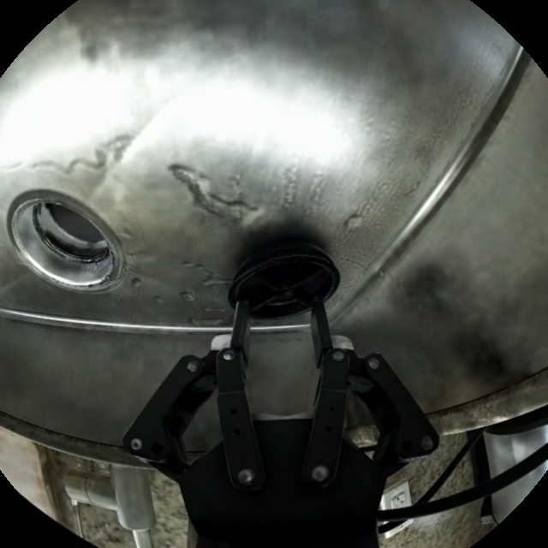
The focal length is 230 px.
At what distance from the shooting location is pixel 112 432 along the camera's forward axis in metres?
0.144

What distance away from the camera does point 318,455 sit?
0.213 ft

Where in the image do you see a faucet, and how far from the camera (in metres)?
(132, 495), 0.137 metres

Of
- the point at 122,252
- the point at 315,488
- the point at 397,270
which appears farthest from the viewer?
the point at 397,270

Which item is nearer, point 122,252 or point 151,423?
point 151,423

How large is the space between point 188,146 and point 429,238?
0.158 metres

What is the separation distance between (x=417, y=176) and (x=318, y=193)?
6.4 cm

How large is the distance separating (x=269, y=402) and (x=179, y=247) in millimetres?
169

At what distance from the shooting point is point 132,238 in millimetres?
131

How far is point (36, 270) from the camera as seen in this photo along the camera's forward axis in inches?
5.06

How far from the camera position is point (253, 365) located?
0.750 feet

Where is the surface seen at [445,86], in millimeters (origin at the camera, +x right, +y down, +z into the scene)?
(85, -93, 65)

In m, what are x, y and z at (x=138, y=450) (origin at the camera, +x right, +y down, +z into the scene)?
(-0.055, 0.072, 0.063)

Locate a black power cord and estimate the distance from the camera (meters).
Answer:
[479,431], 0.104 meters

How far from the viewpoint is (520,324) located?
0.228 ft

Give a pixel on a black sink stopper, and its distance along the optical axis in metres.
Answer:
(281,276), 0.169 metres

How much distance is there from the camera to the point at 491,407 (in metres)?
0.074

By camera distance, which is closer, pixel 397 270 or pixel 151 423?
pixel 151 423

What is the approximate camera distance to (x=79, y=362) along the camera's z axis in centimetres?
17.0

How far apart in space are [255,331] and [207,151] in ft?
0.651
